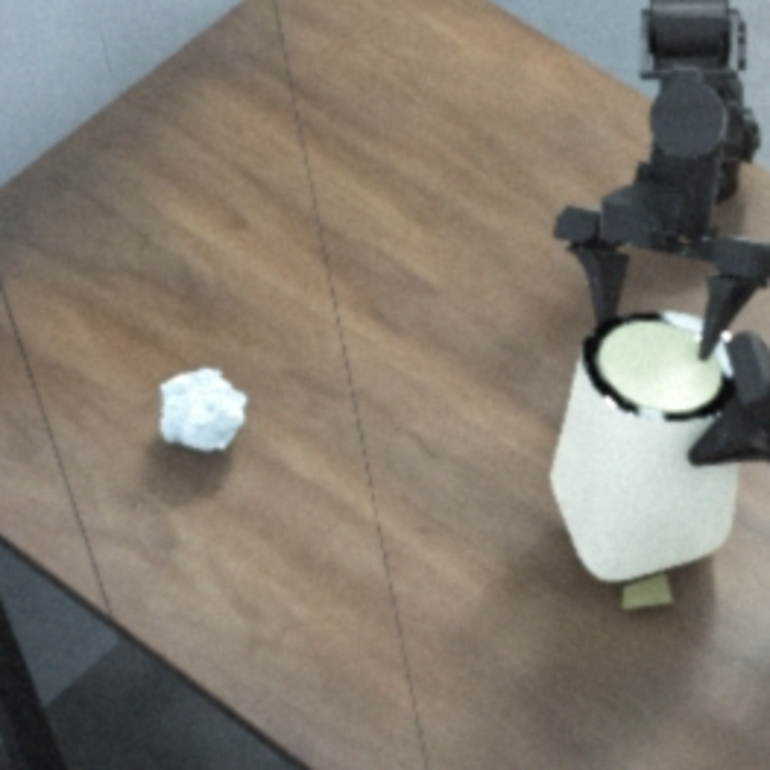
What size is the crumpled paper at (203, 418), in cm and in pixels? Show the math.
True size ≈ 6.6 cm
Edge pixels: (203, 369), (203, 447)
Apparent size = 447 - 369 = 78 px
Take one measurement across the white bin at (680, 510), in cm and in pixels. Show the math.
True size ≈ 21.6 cm
Edge pixels: (639, 313), (649, 573)
Apparent size = sqrt((649 - 639)^2 + (573 - 313)^2) = 260 px
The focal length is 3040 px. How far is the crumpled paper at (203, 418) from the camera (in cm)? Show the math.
Depth = focal length * true size / apparent size = 3040 * 6.6 / 78 = 257.2 cm
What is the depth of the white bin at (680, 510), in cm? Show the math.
Depth = focal length * true size / apparent size = 3040 * 21.6 / 260 = 252.6 cm
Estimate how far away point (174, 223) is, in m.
2.770
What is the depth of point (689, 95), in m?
2.293
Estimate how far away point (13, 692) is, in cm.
309.1
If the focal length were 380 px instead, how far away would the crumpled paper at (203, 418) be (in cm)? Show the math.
Depth = focal length * true size / apparent size = 380 * 6.6 / 78 = 32.2 cm
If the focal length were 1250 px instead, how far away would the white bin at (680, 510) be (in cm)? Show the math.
Depth = focal length * true size / apparent size = 1250 * 21.6 / 260 = 103.8 cm
